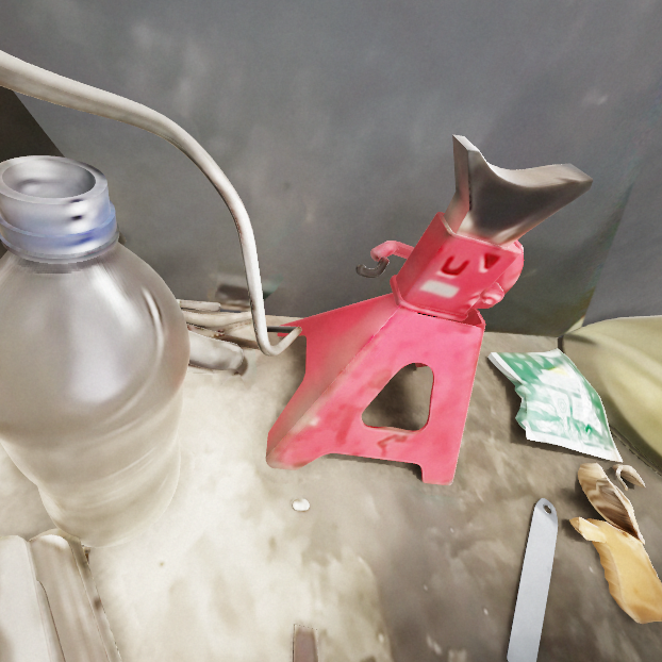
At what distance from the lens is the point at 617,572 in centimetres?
38.0

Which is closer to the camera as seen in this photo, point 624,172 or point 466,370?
point 466,370

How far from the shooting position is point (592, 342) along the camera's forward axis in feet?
1.98

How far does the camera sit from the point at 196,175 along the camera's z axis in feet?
0.93

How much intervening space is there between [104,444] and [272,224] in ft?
0.87

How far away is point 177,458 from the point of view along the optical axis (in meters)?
0.24

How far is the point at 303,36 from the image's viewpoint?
225mm

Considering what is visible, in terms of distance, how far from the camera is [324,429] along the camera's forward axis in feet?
1.05

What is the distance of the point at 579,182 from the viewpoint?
0.21 metres

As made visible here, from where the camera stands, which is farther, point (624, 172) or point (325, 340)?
point (624, 172)

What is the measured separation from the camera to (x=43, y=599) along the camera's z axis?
189 mm

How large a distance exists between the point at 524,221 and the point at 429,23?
168 millimetres

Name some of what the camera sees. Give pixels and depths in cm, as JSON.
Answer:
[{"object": "grey metal strip", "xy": [540, 540], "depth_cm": 38.4}, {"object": "translucent plastic bottle", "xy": [64, 383], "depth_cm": 10.9}, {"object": "red jack stand", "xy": [397, 326], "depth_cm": 28.2}]

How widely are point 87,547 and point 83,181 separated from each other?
0.26 meters

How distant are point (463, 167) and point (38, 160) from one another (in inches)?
8.21

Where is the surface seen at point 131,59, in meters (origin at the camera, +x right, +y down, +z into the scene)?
(-0.145, -0.198, 0.211)

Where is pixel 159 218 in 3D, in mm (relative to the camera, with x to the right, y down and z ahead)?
(-173, -115, 309)

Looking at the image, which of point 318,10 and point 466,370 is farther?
point 466,370
